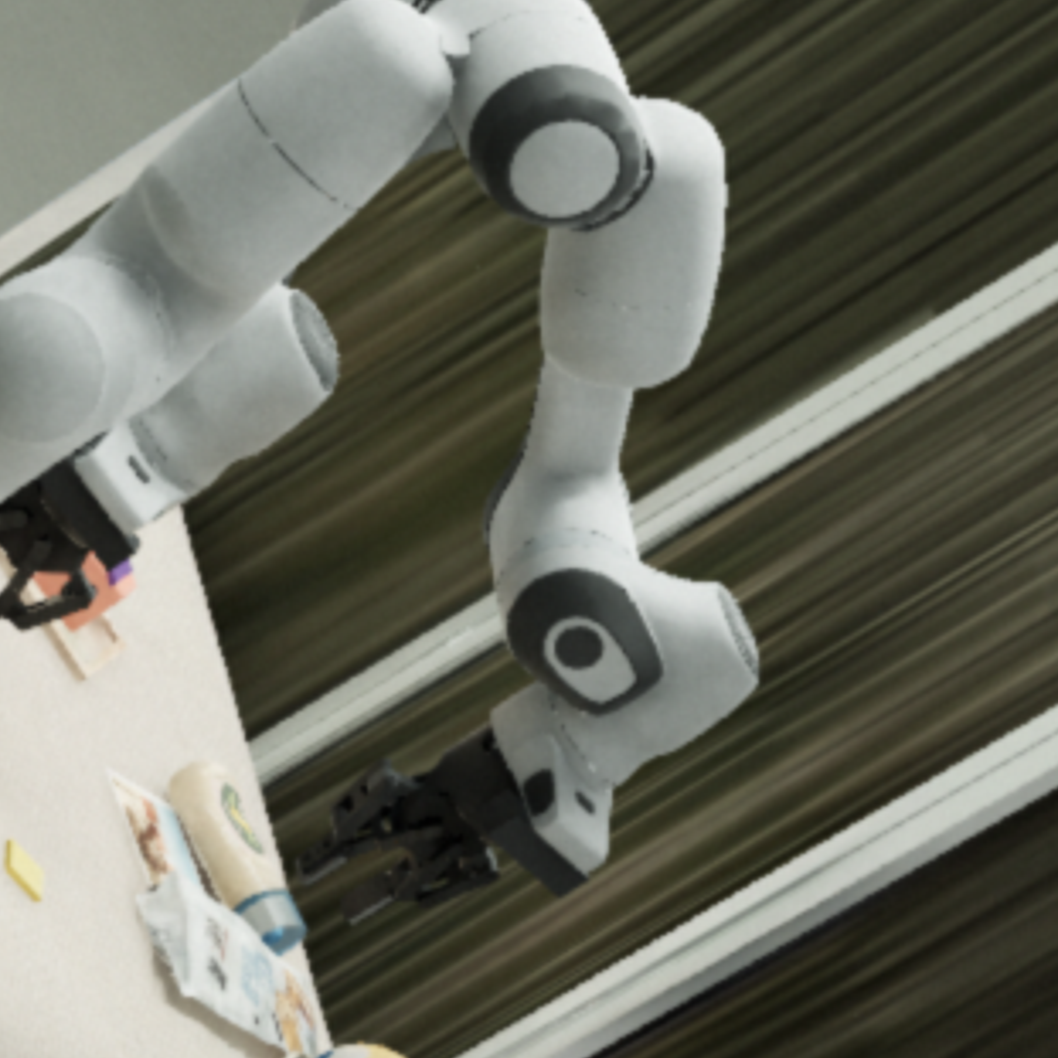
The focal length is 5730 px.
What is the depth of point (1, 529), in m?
4.01
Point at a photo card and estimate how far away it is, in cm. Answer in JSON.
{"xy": [161, 855], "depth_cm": 424.9}
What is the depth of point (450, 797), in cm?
383.5
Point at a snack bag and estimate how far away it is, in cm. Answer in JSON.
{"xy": [263, 991], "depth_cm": 418.4}
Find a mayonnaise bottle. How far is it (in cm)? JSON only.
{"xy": [233, 875], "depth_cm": 428.1}
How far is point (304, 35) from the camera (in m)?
3.52
